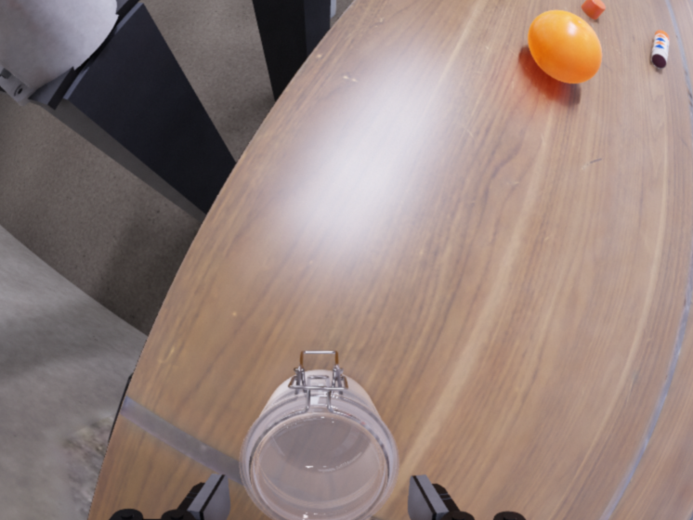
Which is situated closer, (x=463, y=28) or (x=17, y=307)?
(x=463, y=28)

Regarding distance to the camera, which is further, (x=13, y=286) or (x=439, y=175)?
(x=13, y=286)

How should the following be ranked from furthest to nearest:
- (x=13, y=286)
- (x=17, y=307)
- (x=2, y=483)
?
(x=13, y=286) > (x=17, y=307) > (x=2, y=483)

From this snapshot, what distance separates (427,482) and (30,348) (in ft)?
2.587

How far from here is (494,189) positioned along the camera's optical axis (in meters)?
0.262

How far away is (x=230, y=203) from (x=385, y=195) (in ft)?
0.373

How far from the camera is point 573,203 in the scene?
267 mm

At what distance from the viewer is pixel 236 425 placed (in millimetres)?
223

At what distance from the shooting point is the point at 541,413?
9.43 inches

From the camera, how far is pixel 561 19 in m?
0.225

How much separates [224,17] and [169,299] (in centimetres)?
156.6

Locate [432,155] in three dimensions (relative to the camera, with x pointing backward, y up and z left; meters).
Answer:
(-0.262, 0.082, -0.067)

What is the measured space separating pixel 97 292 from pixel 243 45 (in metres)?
1.130

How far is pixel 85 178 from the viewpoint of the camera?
1.104 meters

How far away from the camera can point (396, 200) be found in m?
0.254

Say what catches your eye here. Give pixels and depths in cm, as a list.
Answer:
- clear jar (329,430): 14.4 cm
- orange (548,43): 23.9 cm

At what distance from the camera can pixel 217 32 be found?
123.0 centimetres

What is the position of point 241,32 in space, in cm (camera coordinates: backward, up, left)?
(-123.5, 98.6, 42.0)
